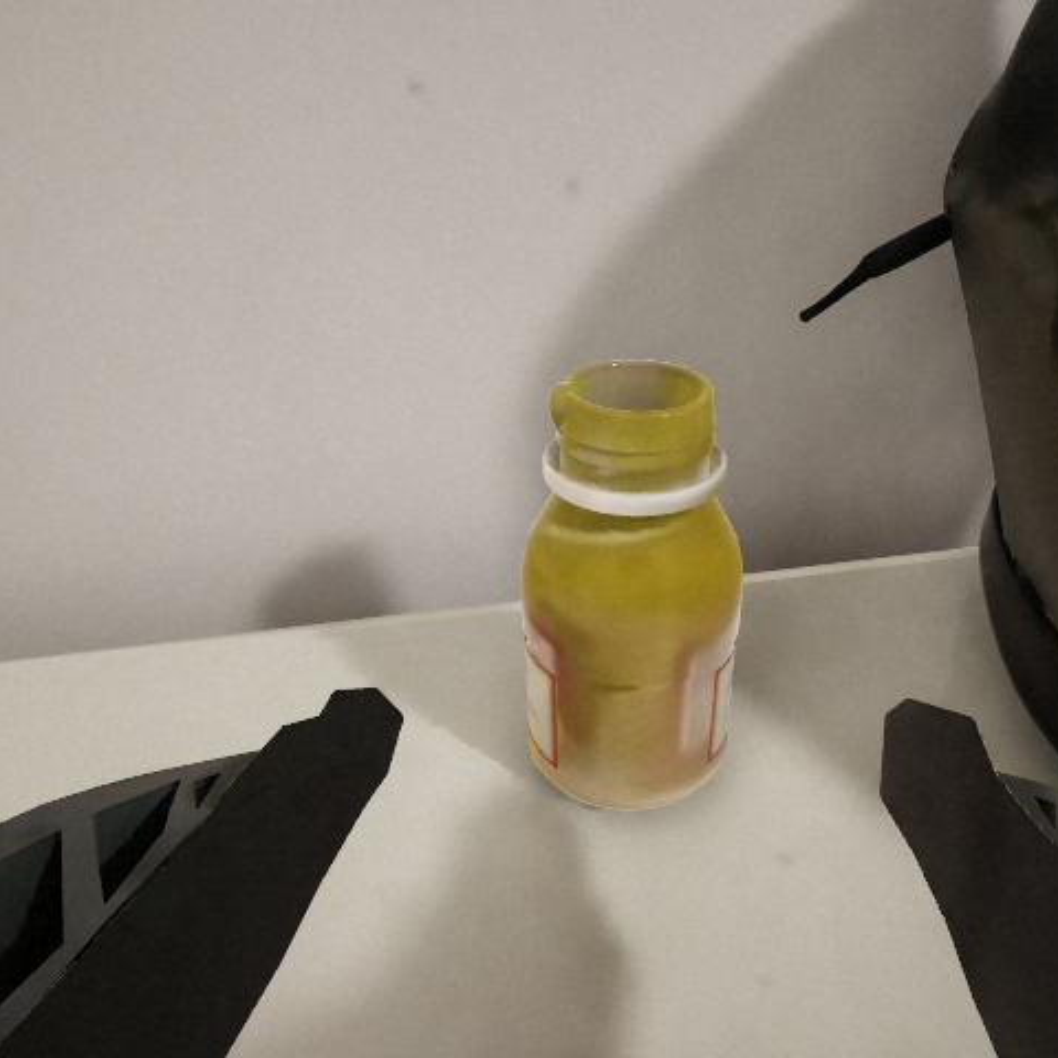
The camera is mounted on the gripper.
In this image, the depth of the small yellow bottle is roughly 15 cm.
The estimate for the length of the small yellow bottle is 8 cm.
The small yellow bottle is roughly 4 cm across.
